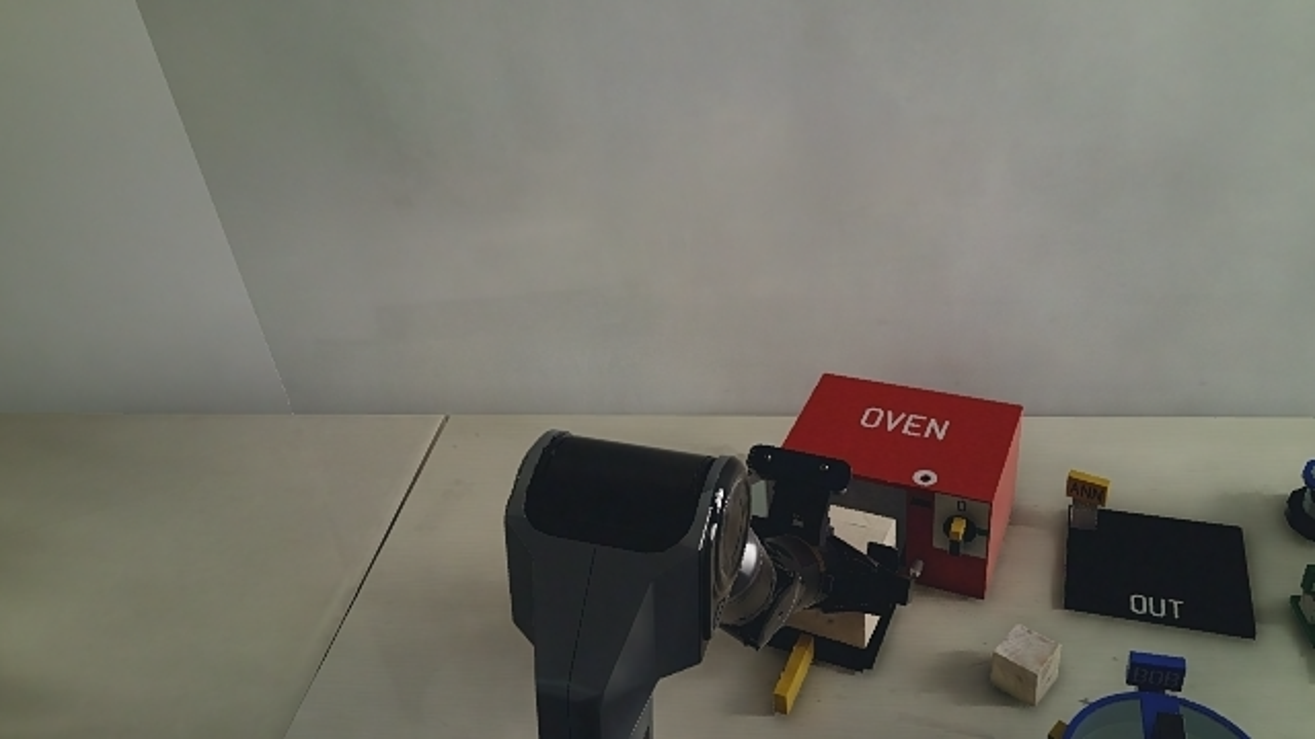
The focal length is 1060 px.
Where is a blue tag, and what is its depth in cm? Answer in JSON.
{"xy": [1161, 672], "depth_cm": 74.5}
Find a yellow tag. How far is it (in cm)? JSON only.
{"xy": [1096, 489], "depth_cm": 97.8}
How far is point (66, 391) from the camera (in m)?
1.372
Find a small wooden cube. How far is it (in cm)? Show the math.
Position in the image: (1032, 659)
Edge pixels: (1010, 693), (1040, 634)
Apparent size = √((1040 - 1010)² + (693 - 634)²) = 66 px
Physical size ≈ 5.4 cm
Distance from the camera = focal length · physical size / apparent size = 1060 · 5.4 / 66 = 86.7 cm
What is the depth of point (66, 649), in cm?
104.7
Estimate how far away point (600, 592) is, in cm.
43.5
